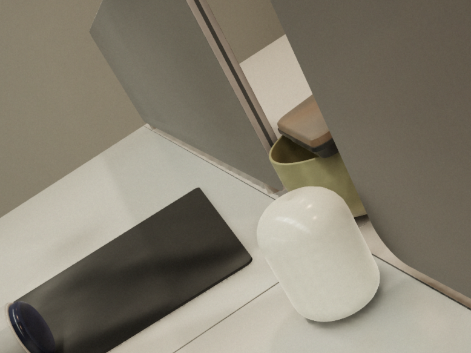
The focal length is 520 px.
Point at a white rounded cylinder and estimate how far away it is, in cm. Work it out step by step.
Pixel: (306, 240)
Edges: (286, 193), (348, 316)
Size in the image = √((348 − 286)² + (316 − 193)²) = 138 px
Actual size ≈ 10.3 cm
Depth = focal length × actual size ÷ size in the image = 520 × 10.3 ÷ 138 = 38.8 cm
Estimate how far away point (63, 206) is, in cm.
135.6
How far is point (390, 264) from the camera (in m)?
0.429
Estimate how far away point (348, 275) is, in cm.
37.8
